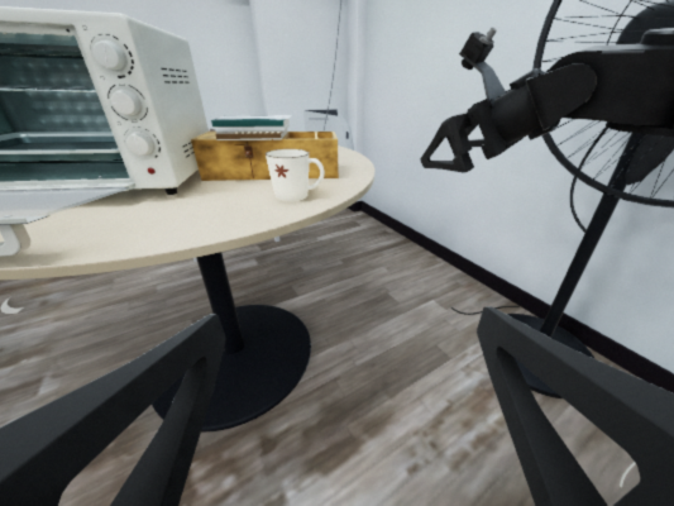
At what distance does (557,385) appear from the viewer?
0.068 meters

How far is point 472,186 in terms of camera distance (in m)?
1.443

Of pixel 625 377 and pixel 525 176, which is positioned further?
pixel 525 176

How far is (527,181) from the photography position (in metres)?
1.187

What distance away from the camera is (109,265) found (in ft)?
1.268

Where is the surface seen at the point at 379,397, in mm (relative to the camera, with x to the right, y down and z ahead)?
(157, 505, 988)

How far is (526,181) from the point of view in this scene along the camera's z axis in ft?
3.911

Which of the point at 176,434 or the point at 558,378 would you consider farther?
the point at 176,434

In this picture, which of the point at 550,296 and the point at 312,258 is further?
the point at 312,258

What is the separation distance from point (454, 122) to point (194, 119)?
22.91 inches

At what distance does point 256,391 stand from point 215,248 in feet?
2.505

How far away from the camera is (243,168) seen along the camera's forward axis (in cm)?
66.7

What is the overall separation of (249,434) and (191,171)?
0.785 metres

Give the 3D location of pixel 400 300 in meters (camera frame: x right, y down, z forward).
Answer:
(0.330, 0.241, 1.430)

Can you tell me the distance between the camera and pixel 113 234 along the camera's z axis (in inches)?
17.57

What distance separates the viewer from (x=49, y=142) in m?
0.703

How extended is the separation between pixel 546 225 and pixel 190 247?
1346 mm
